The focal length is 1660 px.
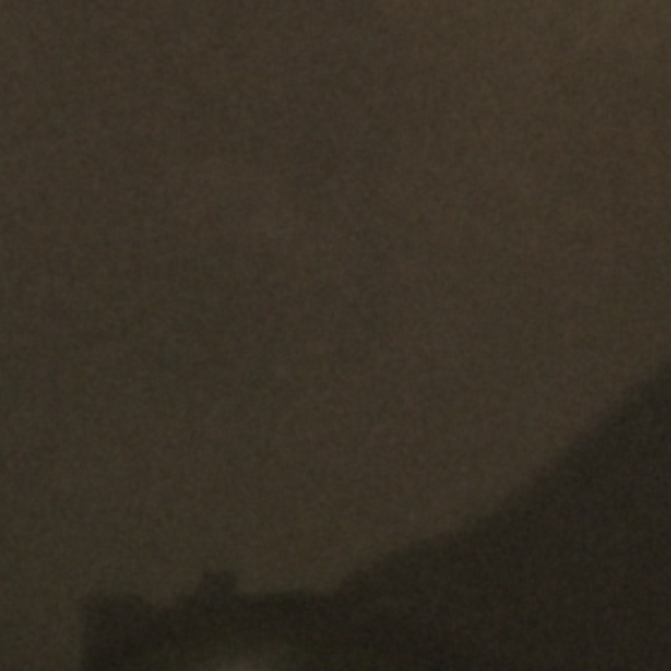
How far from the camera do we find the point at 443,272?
15.95 inches

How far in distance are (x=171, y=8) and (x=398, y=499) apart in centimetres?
13.3

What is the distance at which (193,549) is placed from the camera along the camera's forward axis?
427 mm

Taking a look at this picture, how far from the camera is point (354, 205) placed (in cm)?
40.5

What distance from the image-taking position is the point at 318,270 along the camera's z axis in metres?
0.409

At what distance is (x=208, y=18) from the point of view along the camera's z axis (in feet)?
1.320

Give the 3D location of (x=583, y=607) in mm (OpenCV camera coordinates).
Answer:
(62, 68, 415)

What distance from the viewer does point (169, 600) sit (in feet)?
1.411

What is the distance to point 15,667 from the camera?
43.9cm

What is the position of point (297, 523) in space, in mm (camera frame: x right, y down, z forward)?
(-10, 47, 422)

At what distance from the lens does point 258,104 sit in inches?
15.92

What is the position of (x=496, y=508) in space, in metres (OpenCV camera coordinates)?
(0.040, 0.043, 0.414)

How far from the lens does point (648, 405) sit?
40.4 cm
